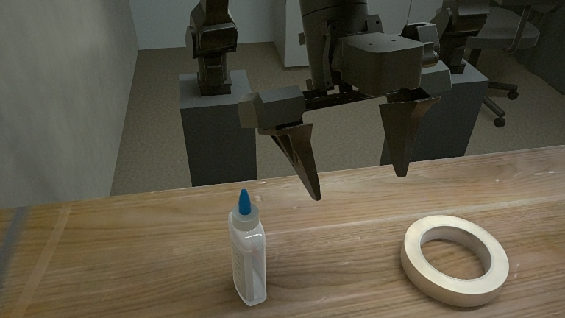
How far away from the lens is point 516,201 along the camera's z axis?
23.71 inches

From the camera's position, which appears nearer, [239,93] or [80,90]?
[239,93]

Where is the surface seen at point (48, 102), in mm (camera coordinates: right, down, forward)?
(-704, -170, 1283)

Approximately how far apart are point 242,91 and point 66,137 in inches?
33.03

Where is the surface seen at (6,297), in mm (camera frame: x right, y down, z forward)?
(-304, 153, 470)

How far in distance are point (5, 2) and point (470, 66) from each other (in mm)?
1143

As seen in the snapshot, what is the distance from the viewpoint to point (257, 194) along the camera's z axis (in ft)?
1.99

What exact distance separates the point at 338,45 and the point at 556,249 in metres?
0.42

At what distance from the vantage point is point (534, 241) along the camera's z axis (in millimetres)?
543

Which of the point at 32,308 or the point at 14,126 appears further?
the point at 14,126

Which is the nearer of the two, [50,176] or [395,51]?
[395,51]

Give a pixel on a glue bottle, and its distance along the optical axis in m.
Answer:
(252, 240), 0.408 m

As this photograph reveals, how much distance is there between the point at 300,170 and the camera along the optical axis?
36.6 cm

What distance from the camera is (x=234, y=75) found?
2.950 feet

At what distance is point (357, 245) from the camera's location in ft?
1.76

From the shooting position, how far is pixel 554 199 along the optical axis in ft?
1.99

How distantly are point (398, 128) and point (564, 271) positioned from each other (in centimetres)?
30.2

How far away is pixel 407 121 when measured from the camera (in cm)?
38.3
